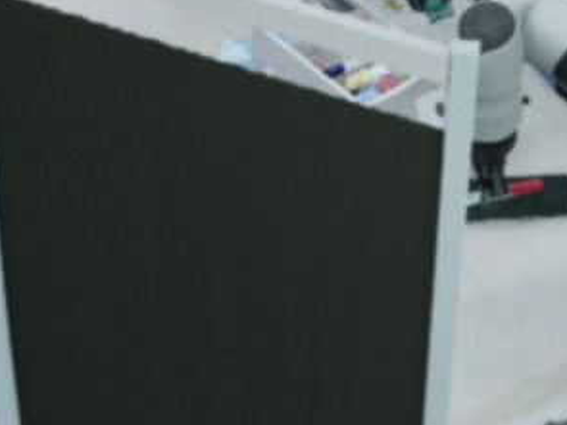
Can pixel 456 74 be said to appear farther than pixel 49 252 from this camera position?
No

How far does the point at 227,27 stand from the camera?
13.322 ft

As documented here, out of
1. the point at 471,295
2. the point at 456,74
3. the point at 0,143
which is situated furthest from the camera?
the point at 471,295

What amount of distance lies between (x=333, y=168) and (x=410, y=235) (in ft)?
0.33

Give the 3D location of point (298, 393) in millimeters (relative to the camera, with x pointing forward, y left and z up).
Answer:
(3007, -16, -190)

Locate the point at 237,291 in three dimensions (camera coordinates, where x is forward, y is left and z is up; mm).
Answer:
(2921, 47, -81)

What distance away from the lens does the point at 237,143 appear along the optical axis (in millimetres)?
2745

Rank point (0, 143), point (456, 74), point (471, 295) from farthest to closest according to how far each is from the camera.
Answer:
point (471, 295), point (0, 143), point (456, 74)

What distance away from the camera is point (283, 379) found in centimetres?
299.9

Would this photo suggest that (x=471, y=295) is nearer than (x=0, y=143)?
No

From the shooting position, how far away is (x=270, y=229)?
282.2 centimetres

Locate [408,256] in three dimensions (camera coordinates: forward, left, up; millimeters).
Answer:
(2765, -121, -43)

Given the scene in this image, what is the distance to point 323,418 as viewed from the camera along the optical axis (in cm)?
302.0

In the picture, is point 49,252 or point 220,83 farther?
point 49,252

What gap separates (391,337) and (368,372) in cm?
7.2

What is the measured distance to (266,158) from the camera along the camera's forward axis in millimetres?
2744

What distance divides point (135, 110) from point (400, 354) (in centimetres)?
37.5

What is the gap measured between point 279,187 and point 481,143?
0.79 metres

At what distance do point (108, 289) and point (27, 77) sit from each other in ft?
1.00

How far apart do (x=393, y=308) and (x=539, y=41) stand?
695mm

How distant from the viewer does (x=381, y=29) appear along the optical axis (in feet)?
8.37

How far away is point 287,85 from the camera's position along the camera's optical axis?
2.65 meters

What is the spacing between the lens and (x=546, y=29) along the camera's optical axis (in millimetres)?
3424
